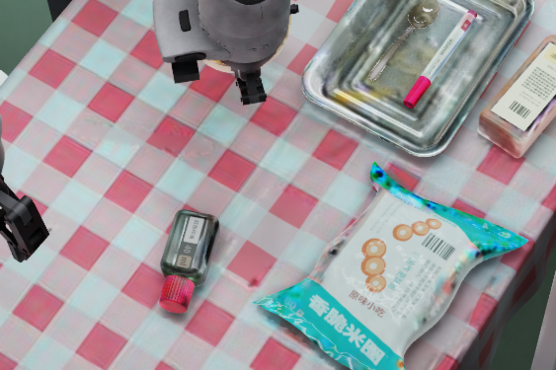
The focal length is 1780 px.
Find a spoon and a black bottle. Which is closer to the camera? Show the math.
Spoon: pixel (429, 14), depth ~ 204.5 cm
Black bottle: pixel (190, 260), depth ~ 185.1 cm
Depths: 185.1 < 204.5
Closer: black bottle
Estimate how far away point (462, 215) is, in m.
1.902
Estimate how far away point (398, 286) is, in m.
1.830
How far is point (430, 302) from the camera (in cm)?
182.8
